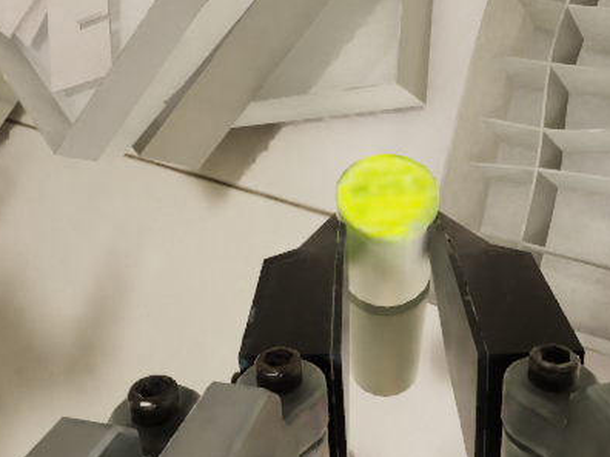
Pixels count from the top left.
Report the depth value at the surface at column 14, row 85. around 250 mm
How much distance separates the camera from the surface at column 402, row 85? around 249 mm
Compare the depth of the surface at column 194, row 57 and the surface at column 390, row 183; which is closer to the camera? the surface at column 390, row 183
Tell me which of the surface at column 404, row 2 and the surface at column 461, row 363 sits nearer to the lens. the surface at column 461, row 363
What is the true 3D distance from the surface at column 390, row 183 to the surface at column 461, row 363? around 43 mm
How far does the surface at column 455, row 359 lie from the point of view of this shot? around 100 mm
